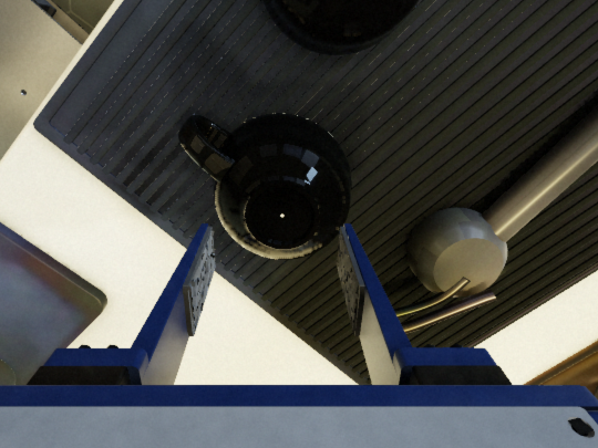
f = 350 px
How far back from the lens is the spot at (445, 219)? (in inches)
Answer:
about 10.9 in
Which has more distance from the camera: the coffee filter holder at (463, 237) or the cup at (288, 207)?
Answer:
the coffee filter holder
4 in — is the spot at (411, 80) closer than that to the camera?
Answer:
no
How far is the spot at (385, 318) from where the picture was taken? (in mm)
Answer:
about 123 mm
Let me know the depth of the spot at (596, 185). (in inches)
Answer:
about 11.3 in
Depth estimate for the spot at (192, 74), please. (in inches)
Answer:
about 9.1 in
